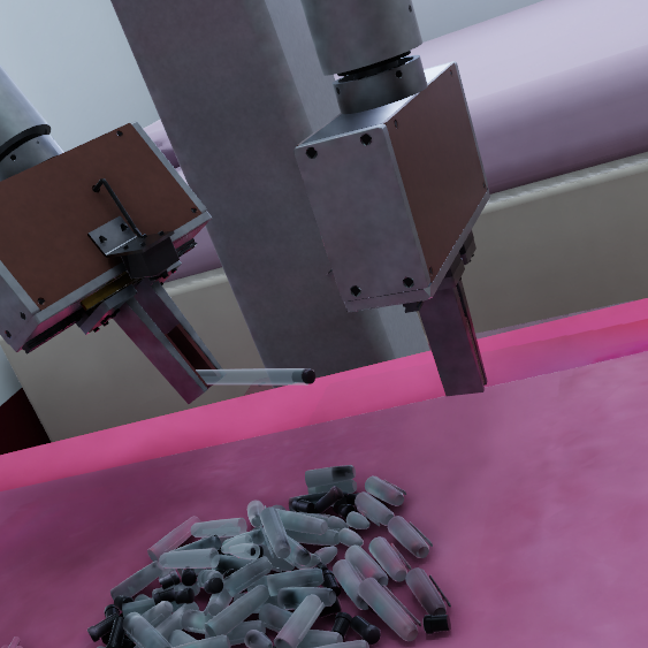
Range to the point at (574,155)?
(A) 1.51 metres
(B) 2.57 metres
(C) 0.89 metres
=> A
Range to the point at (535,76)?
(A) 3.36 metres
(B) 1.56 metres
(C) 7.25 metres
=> B
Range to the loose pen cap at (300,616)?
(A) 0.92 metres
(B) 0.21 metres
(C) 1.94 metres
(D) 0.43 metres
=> D
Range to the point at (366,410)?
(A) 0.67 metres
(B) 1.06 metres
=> A
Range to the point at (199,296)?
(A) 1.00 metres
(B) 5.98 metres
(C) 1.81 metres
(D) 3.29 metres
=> C
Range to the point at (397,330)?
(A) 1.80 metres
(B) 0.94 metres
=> B
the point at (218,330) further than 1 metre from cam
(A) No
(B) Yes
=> B
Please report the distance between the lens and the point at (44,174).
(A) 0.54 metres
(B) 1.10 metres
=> A
